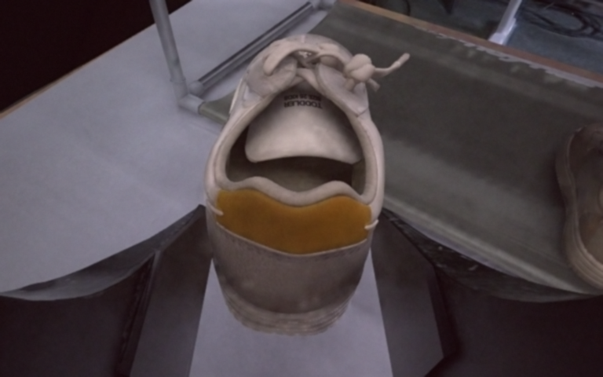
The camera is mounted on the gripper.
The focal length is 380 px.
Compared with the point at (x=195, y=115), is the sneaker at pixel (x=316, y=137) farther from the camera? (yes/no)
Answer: no
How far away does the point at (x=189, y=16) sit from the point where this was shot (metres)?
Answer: 0.487 m
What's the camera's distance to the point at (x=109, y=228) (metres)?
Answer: 0.290 m
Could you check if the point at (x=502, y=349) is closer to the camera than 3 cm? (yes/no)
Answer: no
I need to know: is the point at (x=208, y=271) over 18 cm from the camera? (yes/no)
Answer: no
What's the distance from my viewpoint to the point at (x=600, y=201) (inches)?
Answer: 9.9 in
